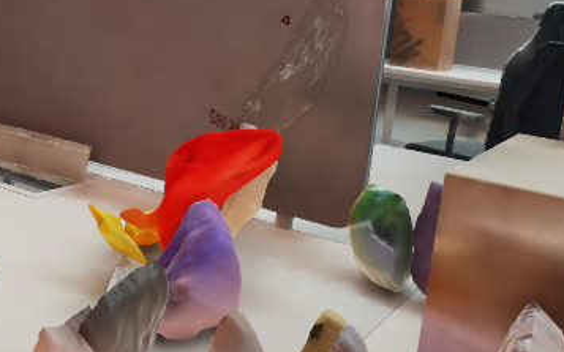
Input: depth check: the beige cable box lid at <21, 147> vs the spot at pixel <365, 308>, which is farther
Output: The more distant is the beige cable box lid at <21, 147>.
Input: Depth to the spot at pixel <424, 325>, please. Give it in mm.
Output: Approximately 558 millimetres.
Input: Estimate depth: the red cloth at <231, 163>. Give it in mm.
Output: About 717 millimetres.
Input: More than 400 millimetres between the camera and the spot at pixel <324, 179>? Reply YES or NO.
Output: YES
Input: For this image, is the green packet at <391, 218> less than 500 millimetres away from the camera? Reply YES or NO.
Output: NO
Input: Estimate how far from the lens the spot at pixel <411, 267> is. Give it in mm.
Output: About 743 millimetres from the camera.
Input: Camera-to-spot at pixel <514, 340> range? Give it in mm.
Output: 447 millimetres.
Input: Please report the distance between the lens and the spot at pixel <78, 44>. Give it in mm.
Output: Its depth is about 1047 millimetres.
